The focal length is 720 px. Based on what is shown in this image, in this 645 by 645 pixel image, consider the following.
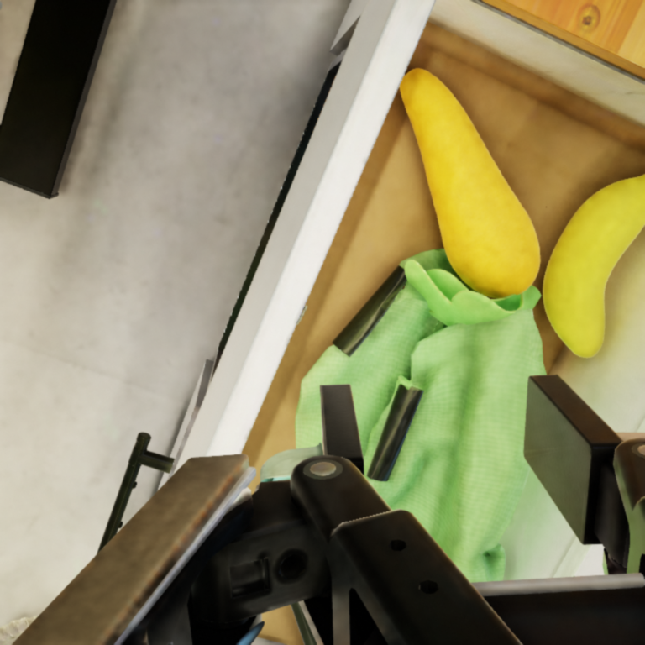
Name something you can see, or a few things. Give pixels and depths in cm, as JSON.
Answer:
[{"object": "yellow banana", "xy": [574, 299], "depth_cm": 33.6}, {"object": "yellow squash", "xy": [458, 173], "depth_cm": 30.2}]

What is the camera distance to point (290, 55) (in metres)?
0.772

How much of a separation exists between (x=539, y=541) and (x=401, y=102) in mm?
213

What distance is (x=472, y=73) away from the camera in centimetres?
31.9

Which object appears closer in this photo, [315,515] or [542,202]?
[315,515]

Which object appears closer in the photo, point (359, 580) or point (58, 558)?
point (359, 580)

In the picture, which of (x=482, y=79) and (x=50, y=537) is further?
(x=50, y=537)

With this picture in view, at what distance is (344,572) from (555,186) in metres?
0.286

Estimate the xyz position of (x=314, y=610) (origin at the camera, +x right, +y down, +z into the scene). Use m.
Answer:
(-0.001, 0.049, 0.122)

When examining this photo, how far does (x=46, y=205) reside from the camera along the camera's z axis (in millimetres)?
798

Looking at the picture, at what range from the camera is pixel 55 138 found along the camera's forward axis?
739 millimetres

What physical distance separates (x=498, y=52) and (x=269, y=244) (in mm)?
153

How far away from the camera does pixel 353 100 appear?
25.6 centimetres

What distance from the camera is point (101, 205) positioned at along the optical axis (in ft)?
2.632

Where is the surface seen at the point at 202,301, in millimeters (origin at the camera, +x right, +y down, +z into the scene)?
(-140, -24, 840)

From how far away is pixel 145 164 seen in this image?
0.793 meters

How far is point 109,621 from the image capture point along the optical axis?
0.083m

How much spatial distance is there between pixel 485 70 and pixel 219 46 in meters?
0.516
